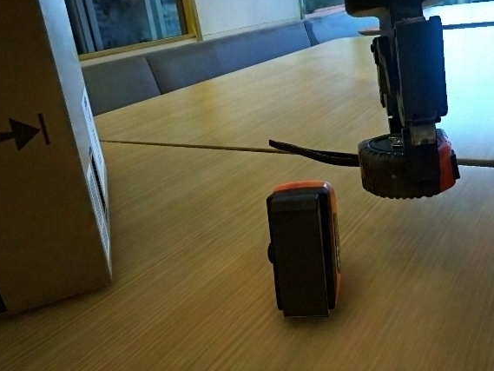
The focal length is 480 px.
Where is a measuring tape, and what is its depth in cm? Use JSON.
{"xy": [289, 211], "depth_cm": 29.0}
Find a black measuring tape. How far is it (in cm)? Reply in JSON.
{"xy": [384, 180], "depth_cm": 33.9}
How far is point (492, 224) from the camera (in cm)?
40.5
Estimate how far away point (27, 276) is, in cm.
35.7
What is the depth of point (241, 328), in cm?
31.5
